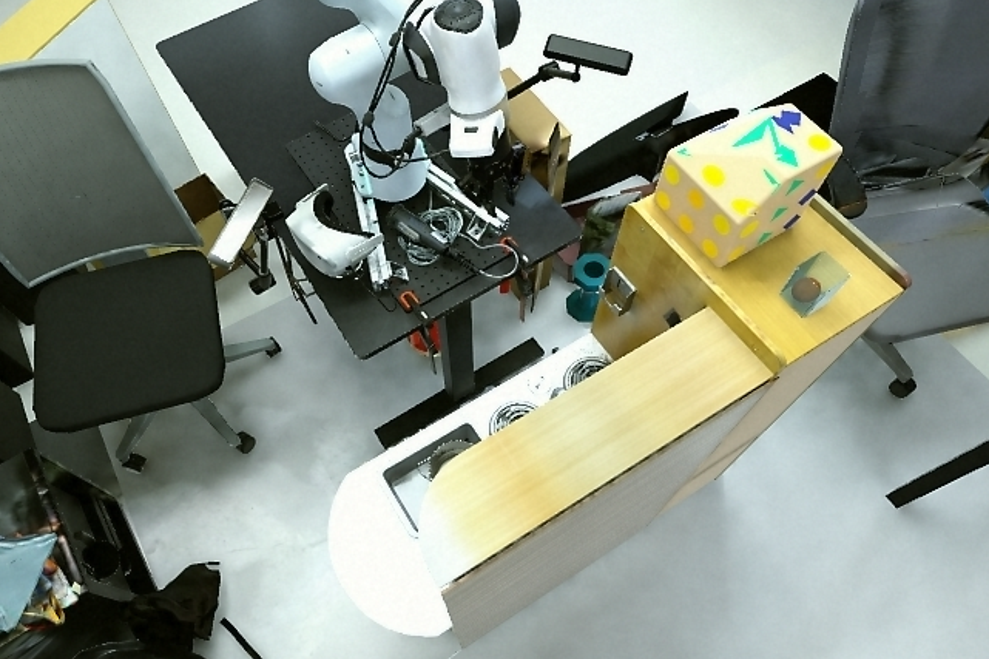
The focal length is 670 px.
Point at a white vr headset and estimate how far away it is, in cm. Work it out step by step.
Position in the image: (326, 253)
Endpoints: (299, 201), (359, 261)
Apparent size = √((359 − 299)² + (261 − 201)²) = 85 px
Real size ≈ 18.8 cm
Distance from the camera = focal length × real size ÷ apparent size = 670 × 18.8 ÷ 85 = 148.2 cm
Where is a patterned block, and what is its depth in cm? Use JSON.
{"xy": [733, 189], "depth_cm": 102.9}
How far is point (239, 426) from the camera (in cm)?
213.8
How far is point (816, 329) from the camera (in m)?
1.07
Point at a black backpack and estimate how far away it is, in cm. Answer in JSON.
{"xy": [165, 607], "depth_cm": 164.4}
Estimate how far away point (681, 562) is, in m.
1.89
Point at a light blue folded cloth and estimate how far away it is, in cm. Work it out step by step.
Position in the image: (2, 574)
Endpoints: (6, 537), (6, 632)
Apparent size = 632 − 537 = 95 px
Real size ≈ 20.1 cm
Distance from the camera = focal length × real size ÷ apparent size = 670 × 20.1 ÷ 95 = 141.8 cm
